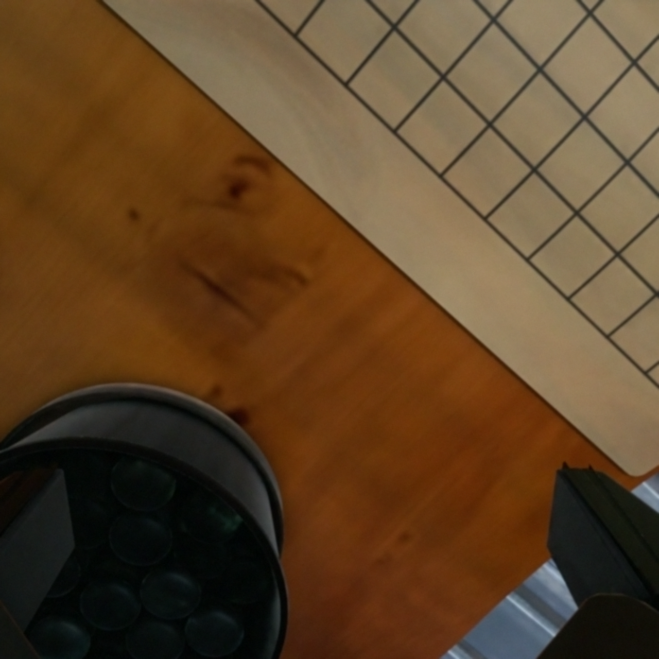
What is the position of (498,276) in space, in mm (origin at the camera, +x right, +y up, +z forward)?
(63, 20, 234)

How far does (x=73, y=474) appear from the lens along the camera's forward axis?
0.206 meters

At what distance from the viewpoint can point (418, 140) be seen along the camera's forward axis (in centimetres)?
21.7

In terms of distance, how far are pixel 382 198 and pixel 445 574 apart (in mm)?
170

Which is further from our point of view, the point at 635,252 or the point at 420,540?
the point at 420,540

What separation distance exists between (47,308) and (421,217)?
0.482 ft

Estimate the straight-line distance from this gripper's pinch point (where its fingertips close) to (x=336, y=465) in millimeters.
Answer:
124

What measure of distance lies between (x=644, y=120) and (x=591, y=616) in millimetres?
202

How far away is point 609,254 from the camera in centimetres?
22.9

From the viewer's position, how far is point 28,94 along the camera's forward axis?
217 millimetres

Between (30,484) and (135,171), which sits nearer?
(30,484)

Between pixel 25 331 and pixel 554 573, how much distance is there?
250mm

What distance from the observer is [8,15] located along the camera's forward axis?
0.210 meters

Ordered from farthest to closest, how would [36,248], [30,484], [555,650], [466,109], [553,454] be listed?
[553,454] > [36,248] > [466,109] > [30,484] > [555,650]

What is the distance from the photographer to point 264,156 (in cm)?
22.5

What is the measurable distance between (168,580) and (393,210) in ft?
0.499

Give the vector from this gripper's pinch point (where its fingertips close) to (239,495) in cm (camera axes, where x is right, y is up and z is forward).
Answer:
(-2.6, -2.7, 6.5)

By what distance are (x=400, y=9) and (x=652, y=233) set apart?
11.9cm

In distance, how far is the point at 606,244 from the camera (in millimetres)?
228

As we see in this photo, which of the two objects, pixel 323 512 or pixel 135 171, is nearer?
pixel 135 171

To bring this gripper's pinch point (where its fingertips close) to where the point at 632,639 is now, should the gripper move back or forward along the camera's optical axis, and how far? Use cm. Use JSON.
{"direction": "back", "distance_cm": 8.4}

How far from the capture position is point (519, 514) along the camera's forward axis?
27.2 centimetres

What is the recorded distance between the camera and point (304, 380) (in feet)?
0.825

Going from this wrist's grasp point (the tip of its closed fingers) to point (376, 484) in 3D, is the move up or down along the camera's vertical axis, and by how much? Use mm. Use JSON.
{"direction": "down", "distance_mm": 38}

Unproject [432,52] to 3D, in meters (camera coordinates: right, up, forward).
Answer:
(0.034, 0.091, 0.206)

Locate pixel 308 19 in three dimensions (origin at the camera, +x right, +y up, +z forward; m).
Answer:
(-0.007, 0.101, 0.203)

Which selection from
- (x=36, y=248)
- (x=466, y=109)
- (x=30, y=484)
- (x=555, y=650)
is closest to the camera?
(x=555, y=650)
